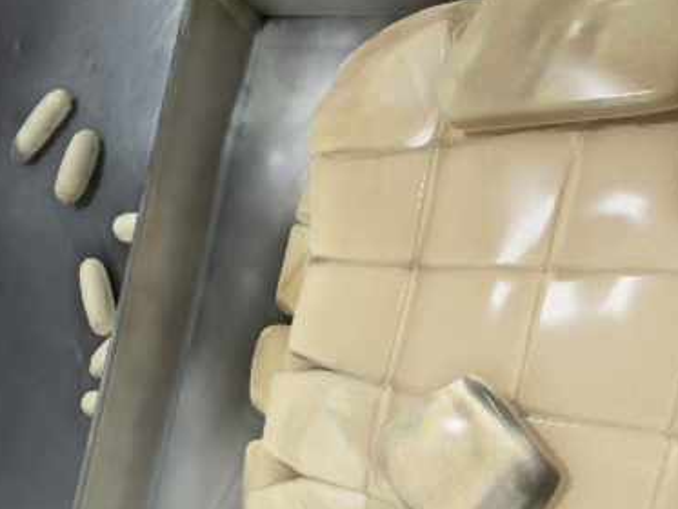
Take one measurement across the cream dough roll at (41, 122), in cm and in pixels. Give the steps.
Physical size ≈ 8.6 cm
Opposite edges: (14, 159), (65, 92)
Size in the image = √((65 - 14)² + (159 - 92)²) = 84 px
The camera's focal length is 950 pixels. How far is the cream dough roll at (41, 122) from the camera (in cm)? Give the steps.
Depth = focal length · physical size / size in the image = 950 · 8.6 / 84 = 97.3 cm
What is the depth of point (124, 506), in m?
0.401
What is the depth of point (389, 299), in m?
0.311
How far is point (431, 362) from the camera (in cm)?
29.4
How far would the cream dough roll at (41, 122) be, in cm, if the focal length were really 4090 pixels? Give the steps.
Depth = focal length · physical size / size in the image = 4090 · 8.6 / 84 = 418.7 cm
